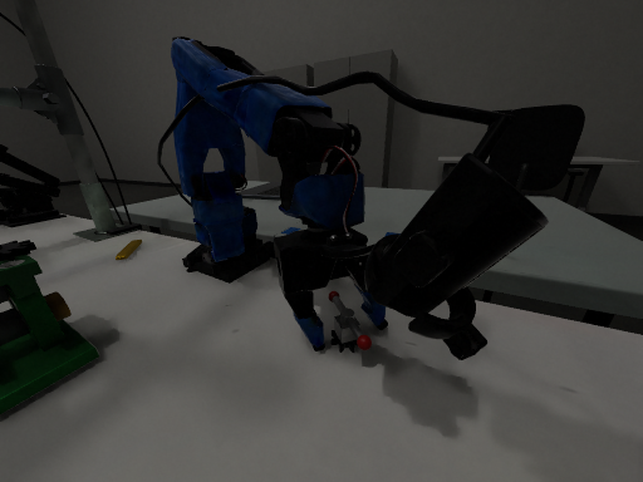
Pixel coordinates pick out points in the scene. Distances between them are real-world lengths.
Judging from the image, how far is the spot at x=288, y=249 from the spot at x=486, y=398? -> 17.2 centimetres.
From the camera's viewpoint, is the spot at x=471, y=206 closer in than the spot at x=290, y=438? (yes/no) -> Yes.
I'd like to know which is nearer the camera: the spot at x=486, y=398 or the spot at x=111, y=476. -> The spot at x=111, y=476.
Guess how far the spot at x=186, y=442 is from the lens. -> 14.5 centimetres.
